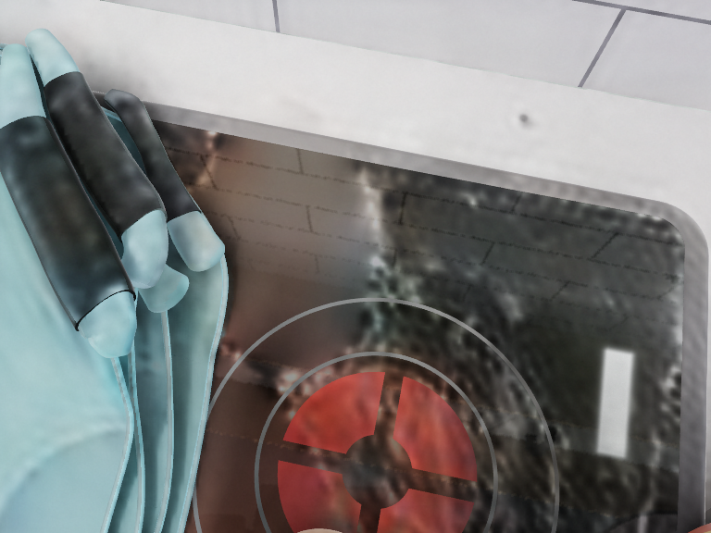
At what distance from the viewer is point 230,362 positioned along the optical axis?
0.176 m

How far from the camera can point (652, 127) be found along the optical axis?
20.9 cm

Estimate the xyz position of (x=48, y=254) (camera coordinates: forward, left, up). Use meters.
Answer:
(0.147, 0.068, 0.003)

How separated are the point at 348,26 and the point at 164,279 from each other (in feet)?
0.331

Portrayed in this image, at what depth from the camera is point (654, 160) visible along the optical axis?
0.673ft

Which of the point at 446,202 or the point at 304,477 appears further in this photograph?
the point at 446,202

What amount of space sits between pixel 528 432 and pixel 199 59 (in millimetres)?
150

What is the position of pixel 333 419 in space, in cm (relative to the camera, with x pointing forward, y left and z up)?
(17.1, 0.6, -3.9)

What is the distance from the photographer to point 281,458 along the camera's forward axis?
16.8 cm

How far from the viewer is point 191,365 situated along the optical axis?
17.4cm

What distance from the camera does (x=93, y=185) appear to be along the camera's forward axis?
16.1 centimetres

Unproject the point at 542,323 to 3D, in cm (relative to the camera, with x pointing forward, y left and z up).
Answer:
(18.2, -5.1, -1.5)

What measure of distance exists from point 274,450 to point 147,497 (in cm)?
3.2

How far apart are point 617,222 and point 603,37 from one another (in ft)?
0.175

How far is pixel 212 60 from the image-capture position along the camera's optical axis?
21.4 cm

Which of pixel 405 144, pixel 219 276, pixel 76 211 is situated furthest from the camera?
pixel 405 144

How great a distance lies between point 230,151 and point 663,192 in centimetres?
13.1

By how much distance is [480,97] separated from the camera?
21.2 centimetres

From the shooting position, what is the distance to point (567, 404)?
17.4 centimetres

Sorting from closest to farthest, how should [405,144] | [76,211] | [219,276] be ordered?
[76,211]
[219,276]
[405,144]

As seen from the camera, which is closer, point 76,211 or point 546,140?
point 76,211

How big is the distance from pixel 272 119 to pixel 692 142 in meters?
0.131

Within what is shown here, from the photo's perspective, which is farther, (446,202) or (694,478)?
(446,202)
